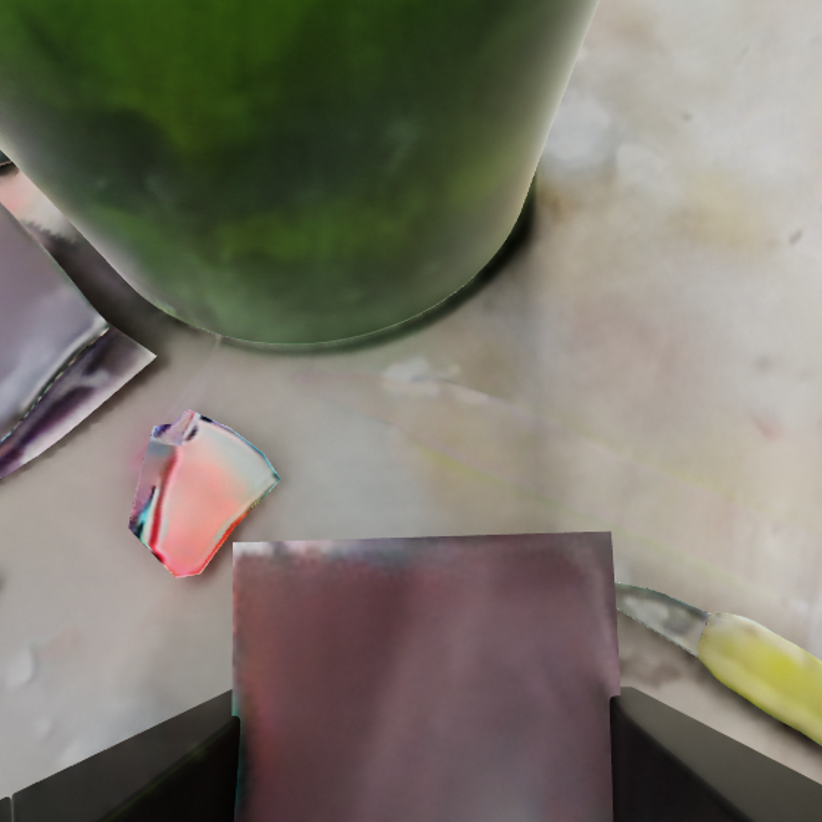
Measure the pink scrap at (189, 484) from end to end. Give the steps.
Actual size ≈ 3.1 cm
Edge pixels: (141, 542), (235, 431)
Apparent size = √((235 - 141)² + (542 - 431)²) = 145 px
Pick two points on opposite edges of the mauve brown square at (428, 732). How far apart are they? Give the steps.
Actual size ≈ 4.2 cm
Edge pixels: (240, 738), (609, 727)
Apparent size = √((609 - 240)² + (738 - 727)²) = 369 px
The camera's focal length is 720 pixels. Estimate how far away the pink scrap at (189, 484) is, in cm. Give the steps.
Distance = focal length · actual size / apparent size = 720 · 3.1 / 145 = 15.4 cm
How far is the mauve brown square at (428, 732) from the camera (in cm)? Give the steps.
Distance = focal length · actual size / apparent size = 720 · 4.2 / 369 = 8.2 cm
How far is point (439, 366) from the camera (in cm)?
17.0
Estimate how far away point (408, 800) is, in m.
0.080
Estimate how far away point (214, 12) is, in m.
0.079
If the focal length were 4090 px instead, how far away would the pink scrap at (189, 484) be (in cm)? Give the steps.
Distance = focal length · actual size / apparent size = 4090 · 3.1 / 145 = 87.4 cm
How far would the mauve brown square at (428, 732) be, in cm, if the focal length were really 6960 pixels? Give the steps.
Distance = focal length · actual size / apparent size = 6960 · 4.2 / 369 = 79.2 cm
